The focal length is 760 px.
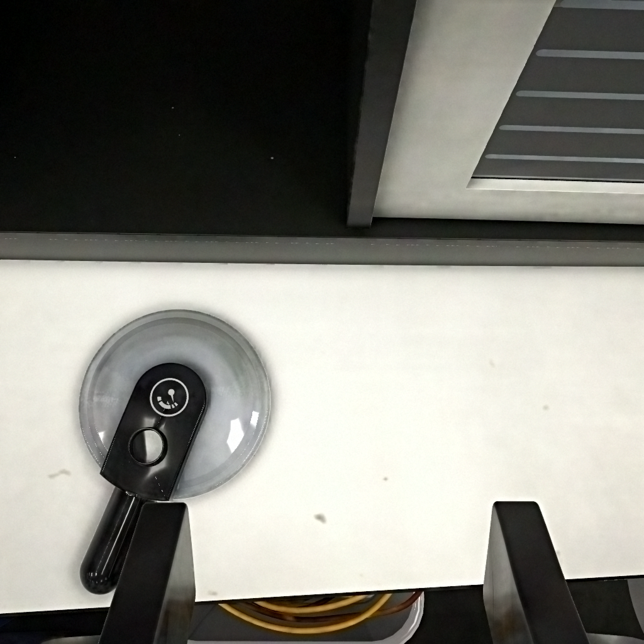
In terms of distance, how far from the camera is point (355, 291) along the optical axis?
0.55m

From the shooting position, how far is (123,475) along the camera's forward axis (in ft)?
1.62

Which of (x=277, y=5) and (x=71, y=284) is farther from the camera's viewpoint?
(x=71, y=284)

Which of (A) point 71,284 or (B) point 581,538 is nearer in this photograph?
(B) point 581,538

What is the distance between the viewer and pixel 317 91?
1.620 feet

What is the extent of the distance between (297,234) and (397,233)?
62 millimetres

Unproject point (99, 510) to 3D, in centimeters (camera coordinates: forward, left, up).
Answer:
(50.8, 14.9, -12.6)

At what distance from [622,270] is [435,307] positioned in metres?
0.14

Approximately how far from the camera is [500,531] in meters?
0.12

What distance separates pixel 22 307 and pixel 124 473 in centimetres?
14.5

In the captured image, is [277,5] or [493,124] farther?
[277,5]

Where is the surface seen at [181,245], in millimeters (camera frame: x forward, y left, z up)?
(513, 95, 52)

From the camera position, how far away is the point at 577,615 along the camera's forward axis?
10.2cm

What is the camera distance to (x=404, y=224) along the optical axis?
472 millimetres

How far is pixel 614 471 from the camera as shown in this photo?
0.52 m

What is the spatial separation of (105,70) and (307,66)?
0.13 metres

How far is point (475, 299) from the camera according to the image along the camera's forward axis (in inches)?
21.41
